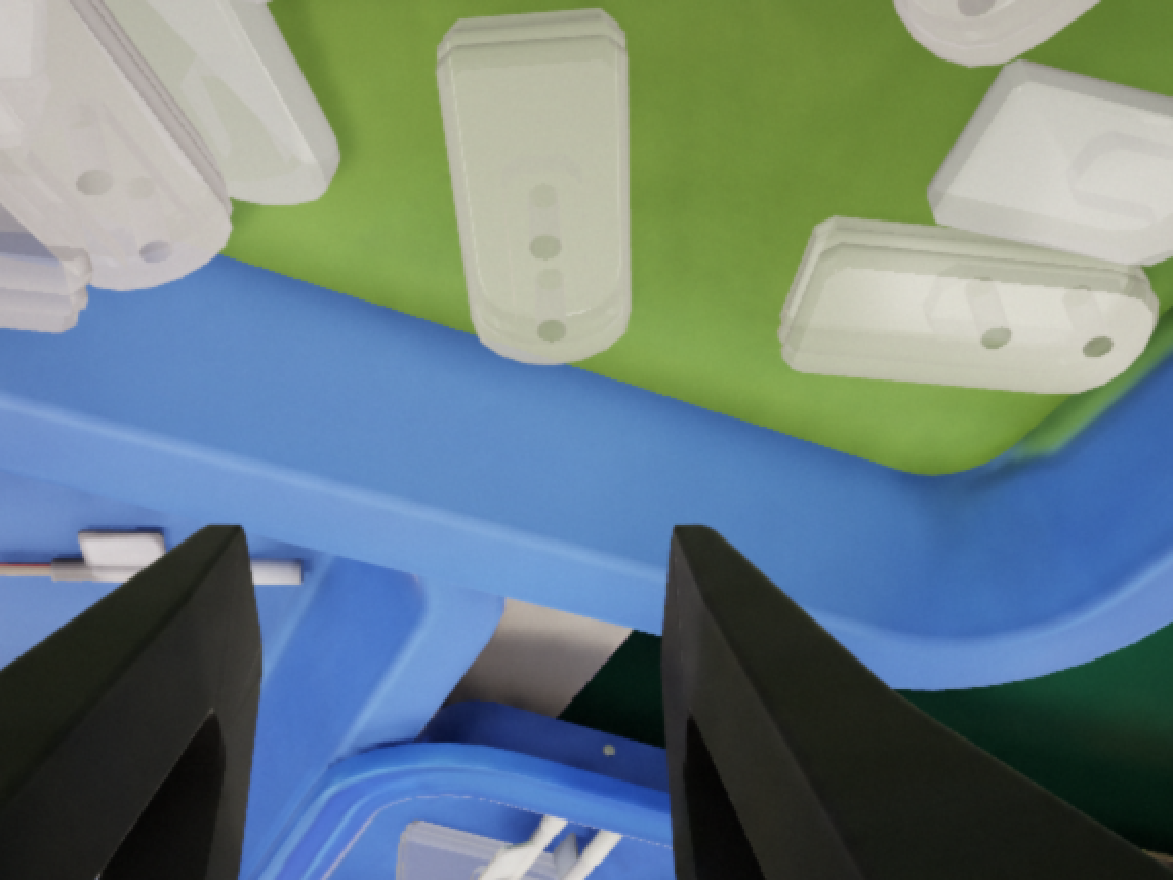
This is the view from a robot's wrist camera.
> From this photo, how wide is the translucent housing at (571, 197) (m)?
0.02 m
> Please report the distance between the lens and the tagged rod at (109, 561). [m]
0.25 m
> Using depth, how far is the tagged rod at (109, 561) from the translucent housing at (571, 197) (m)?
0.14 m
